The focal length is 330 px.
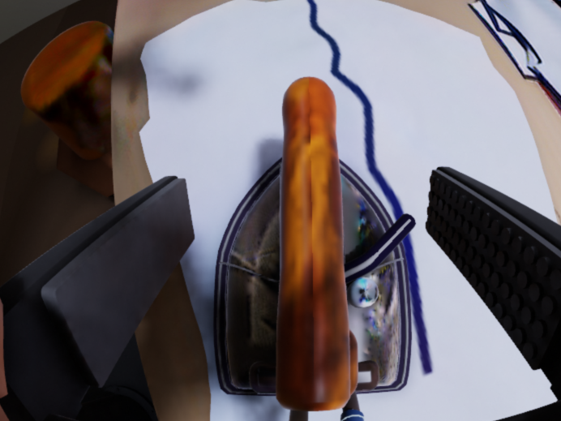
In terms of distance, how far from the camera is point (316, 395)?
10.6 centimetres

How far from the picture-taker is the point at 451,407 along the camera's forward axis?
0.203 meters

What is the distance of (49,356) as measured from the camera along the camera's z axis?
37mm

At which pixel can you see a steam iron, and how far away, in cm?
(301, 263), 13.1 cm

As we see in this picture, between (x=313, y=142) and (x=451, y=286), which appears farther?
(x=451, y=286)

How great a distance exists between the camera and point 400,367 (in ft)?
0.694

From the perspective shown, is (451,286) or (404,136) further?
(404,136)

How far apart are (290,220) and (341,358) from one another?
6.1 centimetres

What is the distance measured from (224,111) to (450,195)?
0.269 m

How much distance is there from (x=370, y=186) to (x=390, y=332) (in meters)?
0.122

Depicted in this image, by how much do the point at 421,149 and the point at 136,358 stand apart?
629 millimetres

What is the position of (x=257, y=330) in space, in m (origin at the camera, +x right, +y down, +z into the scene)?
(-0.015, 0.077, 0.201)

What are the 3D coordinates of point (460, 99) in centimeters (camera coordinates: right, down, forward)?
(18.7, -12.1, 29.8)

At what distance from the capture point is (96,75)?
0.736 meters

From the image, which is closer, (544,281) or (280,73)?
(544,281)

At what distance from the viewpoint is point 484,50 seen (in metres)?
0.323

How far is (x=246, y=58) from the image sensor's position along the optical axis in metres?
0.331

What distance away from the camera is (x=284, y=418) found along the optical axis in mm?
214
